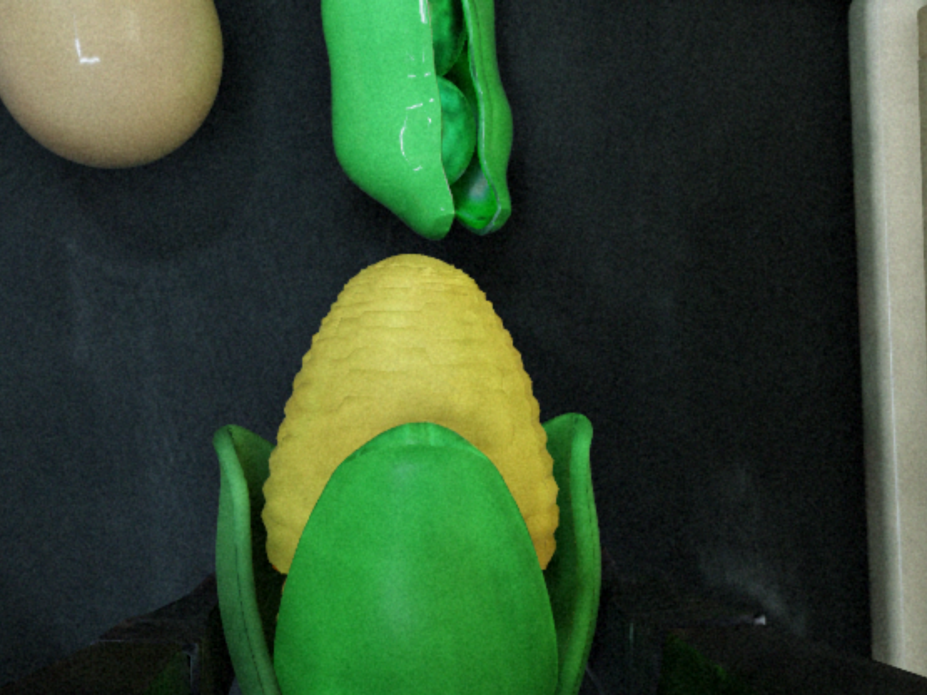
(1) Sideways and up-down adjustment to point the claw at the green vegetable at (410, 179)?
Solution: 3 mm right, 49 mm up.
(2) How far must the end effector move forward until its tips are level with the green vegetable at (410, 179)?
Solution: 52 mm.
